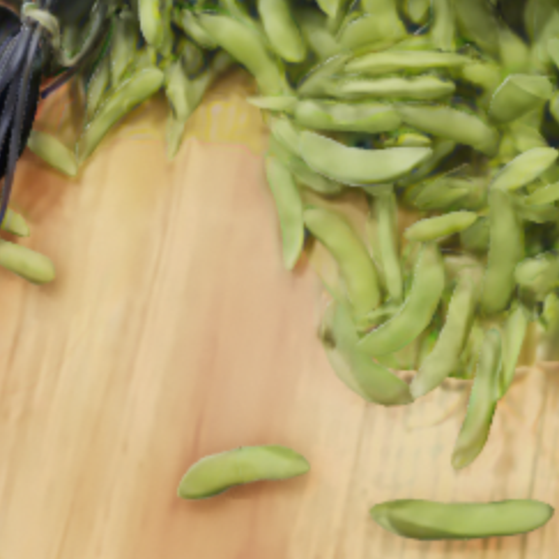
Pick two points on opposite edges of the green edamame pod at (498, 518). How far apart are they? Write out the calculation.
Actual size ≈ 2.9 cm
Endpoints: (465, 521), (551, 515)
Size in pixels = √((551 − 465)² + (521 − 515)²) = 86 px
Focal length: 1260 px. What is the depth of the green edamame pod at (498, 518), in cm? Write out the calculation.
Depth = focal length × actual size ÷ size in pixels = 1260 × 2.9 ÷ 86 = 42.5 cm
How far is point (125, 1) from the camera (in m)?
0.59
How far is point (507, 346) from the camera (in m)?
0.46
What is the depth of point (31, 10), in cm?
56.3
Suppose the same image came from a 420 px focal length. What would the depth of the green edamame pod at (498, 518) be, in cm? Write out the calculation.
Depth = focal length × actual size ÷ size in pixels = 420 × 2.9 ÷ 86 = 14.2 cm
